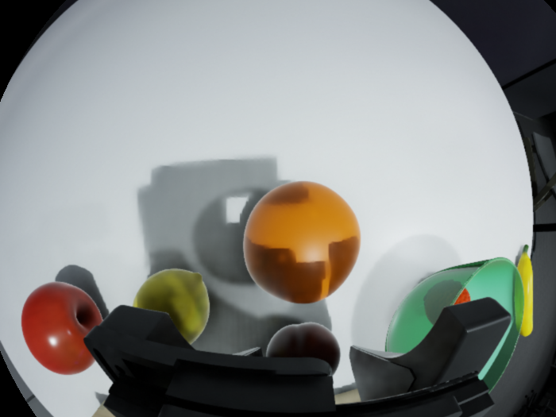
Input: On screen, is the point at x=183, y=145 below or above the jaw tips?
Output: Above.
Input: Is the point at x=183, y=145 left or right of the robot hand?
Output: Left.
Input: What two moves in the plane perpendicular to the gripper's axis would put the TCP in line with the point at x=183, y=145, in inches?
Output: Left 4 in and up 6 in.
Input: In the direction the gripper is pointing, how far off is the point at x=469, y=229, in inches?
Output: ~4 in.
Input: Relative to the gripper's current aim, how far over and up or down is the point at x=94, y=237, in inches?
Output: Left 7 in and up 3 in.
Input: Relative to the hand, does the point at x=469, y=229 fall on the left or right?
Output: Right.
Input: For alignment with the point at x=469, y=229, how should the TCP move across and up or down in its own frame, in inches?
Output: Right 8 in and up 2 in.
